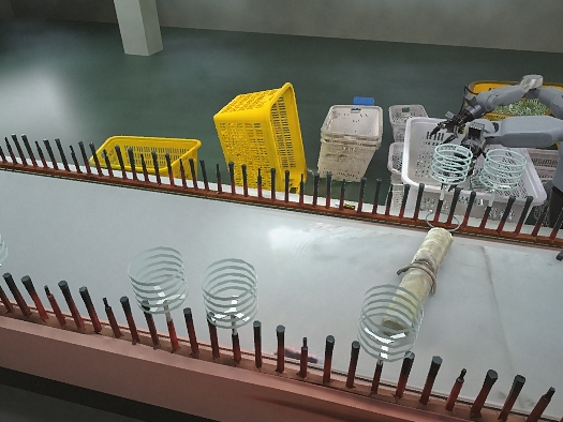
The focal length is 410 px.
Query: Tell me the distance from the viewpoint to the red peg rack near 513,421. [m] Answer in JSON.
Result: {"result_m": 0.836}
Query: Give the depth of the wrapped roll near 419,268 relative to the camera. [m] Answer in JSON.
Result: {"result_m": 1.119}
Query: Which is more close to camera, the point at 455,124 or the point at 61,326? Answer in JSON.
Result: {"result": "point at 61,326"}
